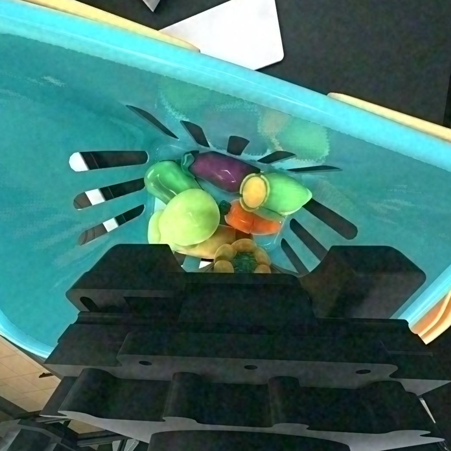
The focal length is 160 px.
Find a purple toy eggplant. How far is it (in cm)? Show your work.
Location: (216, 172)
Endpoints: (211, 183), (222, 153)
Apparent size = √((222 − 211)² + (183 − 153)²) = 32 px
True size ≈ 3.0 cm
Depth = focal length × true size ÷ apparent size = 160 × 3.0 ÷ 32 = 15.0 cm
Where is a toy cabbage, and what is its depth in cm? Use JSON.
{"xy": [183, 224], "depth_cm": 11.4}
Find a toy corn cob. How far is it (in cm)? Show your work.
Location: (286, 187)
Endpoints: (286, 175), (286, 212)
Apparent size = 212 − 175 = 37 px
True size ≈ 3.3 cm
Depth = focal length × true size ÷ apparent size = 160 × 3.3 ÷ 37 = 14.3 cm
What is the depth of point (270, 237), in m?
0.215
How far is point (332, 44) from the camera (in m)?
0.143
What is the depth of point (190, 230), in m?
0.117
